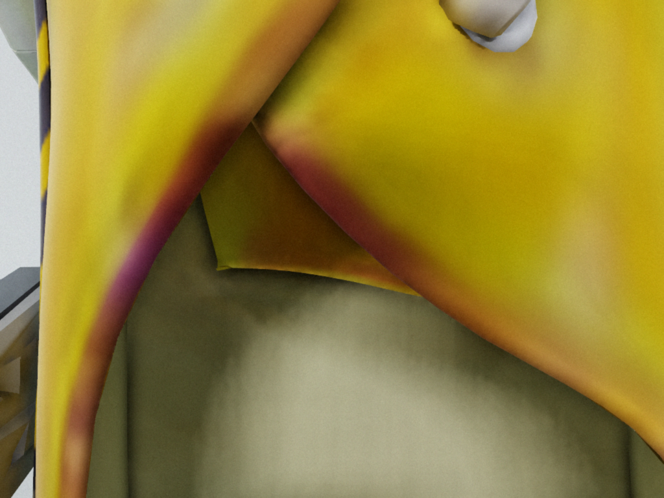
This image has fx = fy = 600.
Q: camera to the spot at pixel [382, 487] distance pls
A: 2.7 in
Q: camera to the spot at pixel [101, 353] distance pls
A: 1.3 in
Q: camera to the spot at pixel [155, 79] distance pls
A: 1.2 in
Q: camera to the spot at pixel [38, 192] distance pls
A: 8.1 in
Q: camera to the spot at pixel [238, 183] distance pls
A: 2.6 in
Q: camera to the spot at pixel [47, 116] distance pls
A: 2.4 in
